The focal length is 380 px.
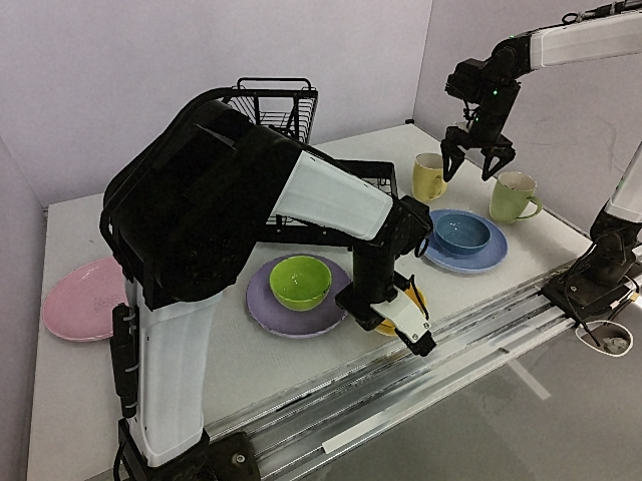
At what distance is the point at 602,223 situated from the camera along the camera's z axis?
65.1cm

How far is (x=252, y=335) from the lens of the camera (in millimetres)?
659

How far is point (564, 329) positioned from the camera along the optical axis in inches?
26.08

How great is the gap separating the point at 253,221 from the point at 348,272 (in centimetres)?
53.9

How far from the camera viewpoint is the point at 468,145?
72.2 cm

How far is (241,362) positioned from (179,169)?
438 mm

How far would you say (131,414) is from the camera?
1.043ft

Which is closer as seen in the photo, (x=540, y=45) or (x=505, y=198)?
(x=540, y=45)

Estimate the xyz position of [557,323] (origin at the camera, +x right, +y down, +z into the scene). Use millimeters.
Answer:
(424, 149, 677)

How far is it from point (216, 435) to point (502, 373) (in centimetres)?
45.5

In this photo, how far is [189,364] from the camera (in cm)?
30.9

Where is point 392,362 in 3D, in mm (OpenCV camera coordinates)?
(115, 196, 606)

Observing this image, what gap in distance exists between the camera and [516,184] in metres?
0.895

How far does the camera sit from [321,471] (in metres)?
0.502

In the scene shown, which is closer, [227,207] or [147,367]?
[227,207]

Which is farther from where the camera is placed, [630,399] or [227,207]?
[630,399]

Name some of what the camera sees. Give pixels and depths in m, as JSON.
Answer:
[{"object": "green mug", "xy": [515, 202], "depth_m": 0.841}, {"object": "dark blue bowl", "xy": [447, 230], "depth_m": 0.853}, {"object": "lime green bowl", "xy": [308, 288], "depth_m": 0.726}]

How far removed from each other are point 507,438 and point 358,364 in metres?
0.236
